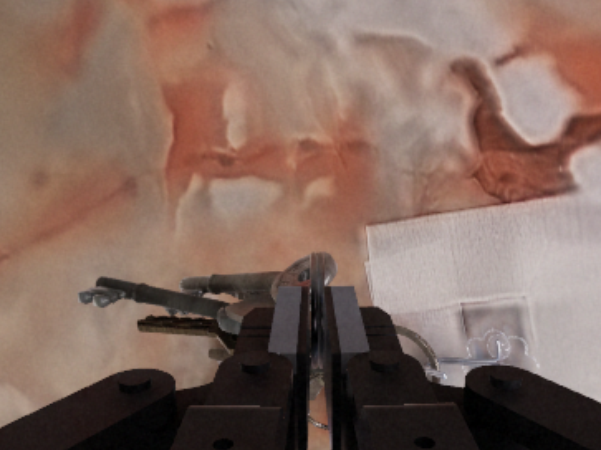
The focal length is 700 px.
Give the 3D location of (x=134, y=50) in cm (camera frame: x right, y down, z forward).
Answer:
(-7.1, -7.4, 30.4)

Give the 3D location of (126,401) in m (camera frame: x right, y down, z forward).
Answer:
(-0.025, 0.026, 0.103)

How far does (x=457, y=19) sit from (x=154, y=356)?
0.20 metres

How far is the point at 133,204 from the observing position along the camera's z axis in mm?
321

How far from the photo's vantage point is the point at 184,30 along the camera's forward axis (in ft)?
0.95

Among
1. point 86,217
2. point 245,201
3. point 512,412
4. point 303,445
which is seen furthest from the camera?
point 86,217

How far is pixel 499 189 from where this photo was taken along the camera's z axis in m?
0.24

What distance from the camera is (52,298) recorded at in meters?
0.36

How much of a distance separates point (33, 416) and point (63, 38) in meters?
0.26

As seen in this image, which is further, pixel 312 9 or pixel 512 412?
pixel 312 9

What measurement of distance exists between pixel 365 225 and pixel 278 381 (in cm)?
16.0

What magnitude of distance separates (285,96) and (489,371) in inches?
7.16

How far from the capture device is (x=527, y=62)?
0.735 ft

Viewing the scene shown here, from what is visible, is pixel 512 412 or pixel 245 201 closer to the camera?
pixel 512 412

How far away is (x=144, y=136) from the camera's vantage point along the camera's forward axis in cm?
31.0

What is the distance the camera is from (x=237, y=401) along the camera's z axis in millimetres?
102

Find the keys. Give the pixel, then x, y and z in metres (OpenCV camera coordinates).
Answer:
(307, 268), at (0.002, 0.011, 0.180)

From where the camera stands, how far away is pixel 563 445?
9.2cm
